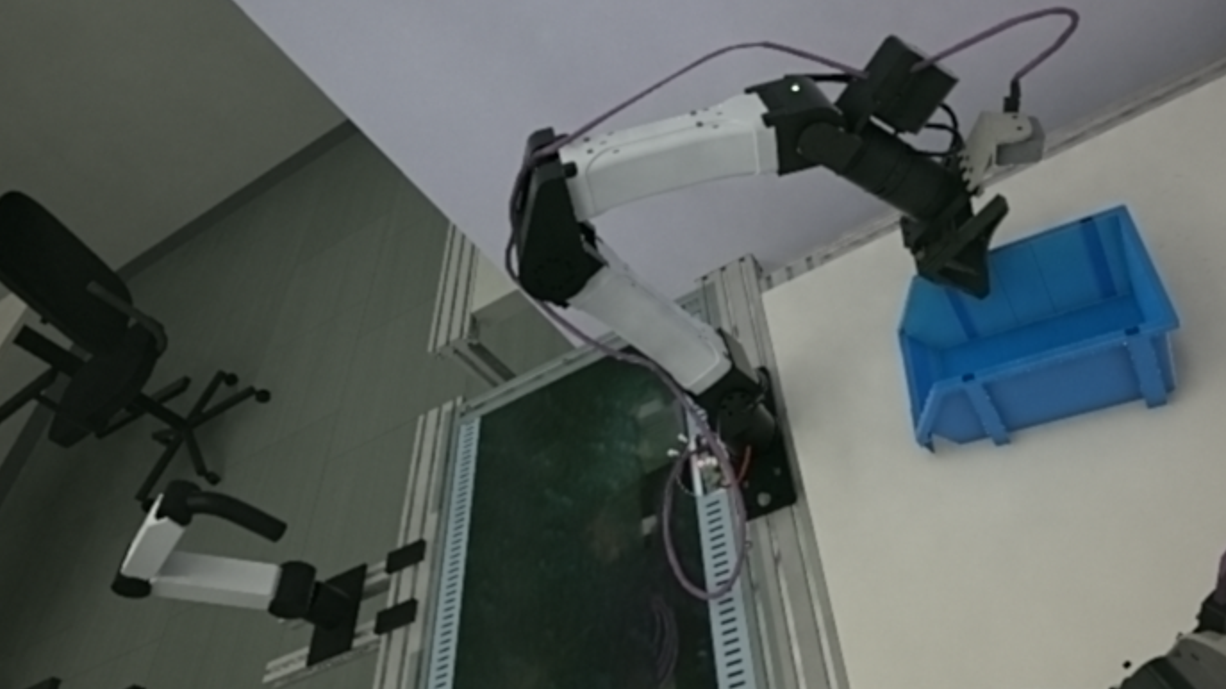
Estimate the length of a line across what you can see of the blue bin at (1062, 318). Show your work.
Real span ≈ 25.8 cm
Edge pixels: (903, 364), (1168, 299)
Apparent span = sqrt((1168 - 903)^2 + (364 - 299)^2) = 273 px
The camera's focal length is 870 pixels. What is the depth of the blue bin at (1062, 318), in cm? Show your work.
Distance = focal length * real span / apparent span = 870 * 25.8 / 273 = 82.2 cm
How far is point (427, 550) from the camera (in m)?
1.205
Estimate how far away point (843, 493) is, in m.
0.904
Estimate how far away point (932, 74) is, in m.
0.732
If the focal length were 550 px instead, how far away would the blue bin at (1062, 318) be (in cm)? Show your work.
Distance = focal length * real span / apparent span = 550 * 25.8 / 273 = 52.0 cm
